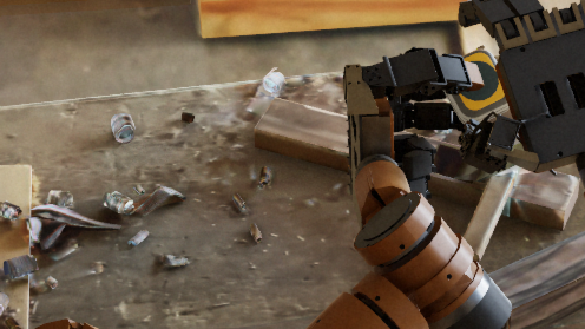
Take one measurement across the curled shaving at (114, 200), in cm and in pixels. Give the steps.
Real size ≈ 3.7 cm
Edge pixels: (103, 195), (132, 209)
Size in the image = √((132 - 103)² + (209 - 195)²) = 32 px
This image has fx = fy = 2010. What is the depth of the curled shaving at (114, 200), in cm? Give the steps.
Depth = focal length × real size / size in the image = 2010 × 3.7 / 32 = 232.4 cm
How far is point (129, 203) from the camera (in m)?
2.31
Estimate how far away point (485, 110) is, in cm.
205.4
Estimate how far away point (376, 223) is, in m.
1.81
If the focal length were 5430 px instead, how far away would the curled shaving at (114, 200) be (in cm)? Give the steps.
Depth = focal length × real size / size in the image = 5430 × 3.7 / 32 = 627.8 cm
